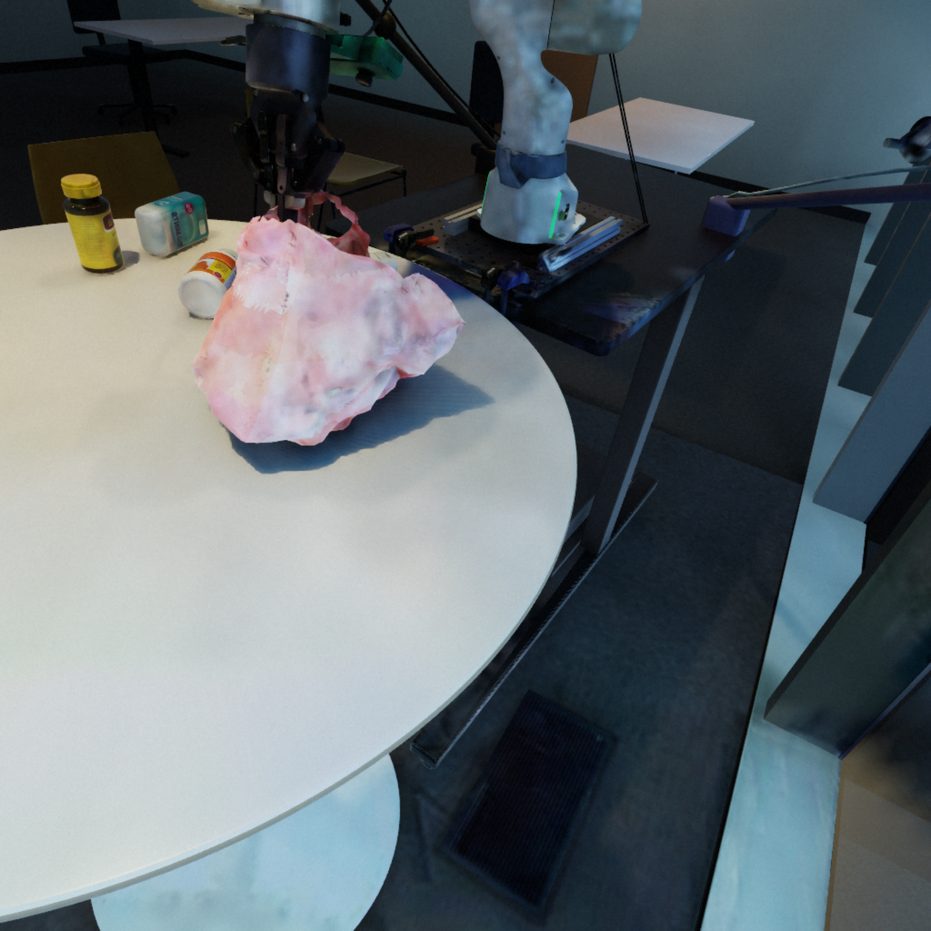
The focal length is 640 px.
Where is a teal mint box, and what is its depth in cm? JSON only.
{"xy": [161, 233], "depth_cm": 84.4}
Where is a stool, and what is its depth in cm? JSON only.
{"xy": [349, 175], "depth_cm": 237.3}
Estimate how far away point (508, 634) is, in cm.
47.5
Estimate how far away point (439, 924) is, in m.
1.220
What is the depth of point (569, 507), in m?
0.581
